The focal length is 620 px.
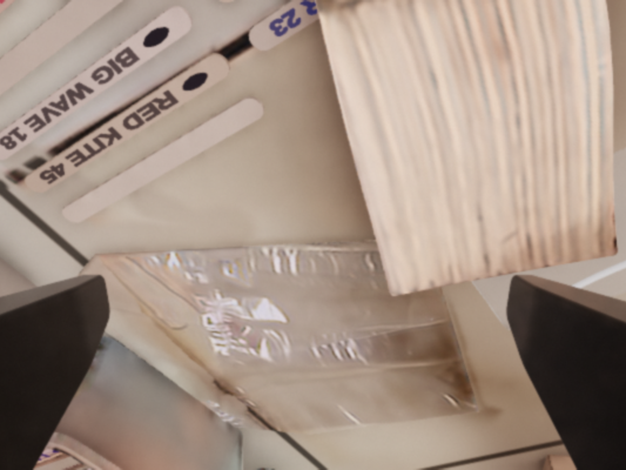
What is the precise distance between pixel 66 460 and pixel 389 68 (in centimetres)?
29.4

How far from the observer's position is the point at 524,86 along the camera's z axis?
7.31 inches

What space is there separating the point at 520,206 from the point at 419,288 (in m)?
0.053

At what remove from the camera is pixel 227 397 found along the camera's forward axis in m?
0.375

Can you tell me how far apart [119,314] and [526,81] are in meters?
0.236

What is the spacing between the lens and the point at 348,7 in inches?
6.99

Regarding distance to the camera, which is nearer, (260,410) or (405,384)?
(405,384)

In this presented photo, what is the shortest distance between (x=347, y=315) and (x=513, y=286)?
0.615ft

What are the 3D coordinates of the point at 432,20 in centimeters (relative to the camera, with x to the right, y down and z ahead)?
(3.4, -6.1, 17.7)

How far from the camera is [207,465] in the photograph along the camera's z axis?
0.363 m

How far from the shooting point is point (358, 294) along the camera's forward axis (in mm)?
303

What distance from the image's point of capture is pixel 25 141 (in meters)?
0.256

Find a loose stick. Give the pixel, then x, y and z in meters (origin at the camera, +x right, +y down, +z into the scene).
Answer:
(297, 9), at (-0.005, -0.076, 0.209)

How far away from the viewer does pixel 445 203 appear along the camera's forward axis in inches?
8.53

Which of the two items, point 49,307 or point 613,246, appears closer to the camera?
point 49,307

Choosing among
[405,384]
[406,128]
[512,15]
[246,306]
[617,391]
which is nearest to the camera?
[617,391]

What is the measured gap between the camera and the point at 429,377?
0.345 meters

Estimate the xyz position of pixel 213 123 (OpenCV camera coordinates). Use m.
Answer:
(-0.039, -0.043, 0.243)
